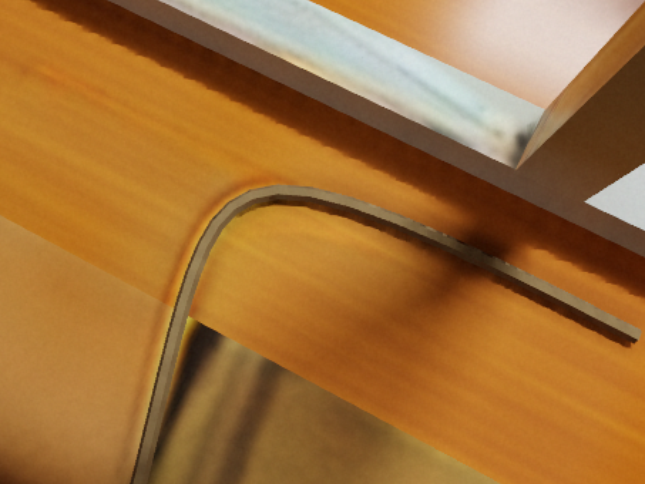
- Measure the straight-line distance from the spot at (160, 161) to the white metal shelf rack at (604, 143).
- about 16.5 centimetres
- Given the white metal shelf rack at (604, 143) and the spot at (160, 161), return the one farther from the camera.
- the spot at (160, 161)
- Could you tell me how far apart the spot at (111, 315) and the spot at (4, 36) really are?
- about 12.4 centimetres
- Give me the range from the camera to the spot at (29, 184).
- about 32.1 centimetres
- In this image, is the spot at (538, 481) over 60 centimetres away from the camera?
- no
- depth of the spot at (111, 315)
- about 31.3 centimetres
